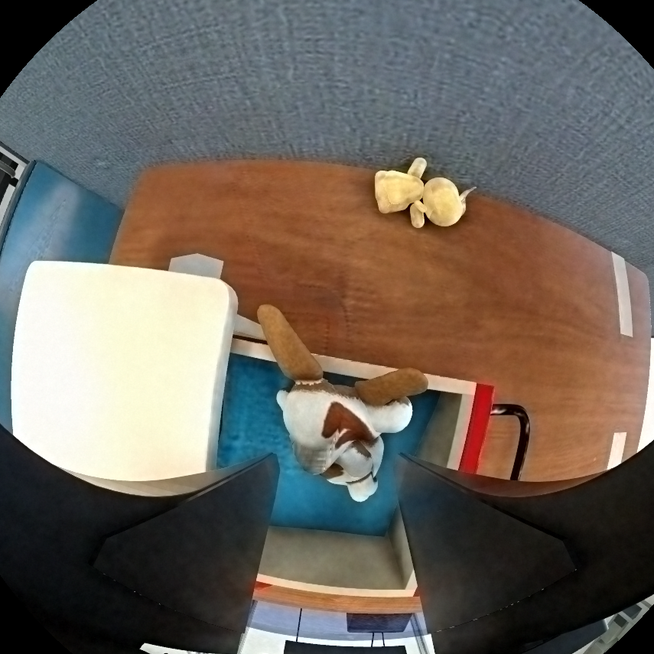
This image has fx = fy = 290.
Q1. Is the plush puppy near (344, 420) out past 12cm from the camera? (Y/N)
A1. N

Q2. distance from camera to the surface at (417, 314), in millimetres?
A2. 193

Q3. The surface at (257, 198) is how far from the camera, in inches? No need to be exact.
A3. 8

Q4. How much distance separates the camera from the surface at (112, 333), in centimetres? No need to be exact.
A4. 9

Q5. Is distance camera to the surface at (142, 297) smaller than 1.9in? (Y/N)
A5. N

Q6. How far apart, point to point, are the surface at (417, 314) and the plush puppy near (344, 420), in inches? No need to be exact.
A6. 5

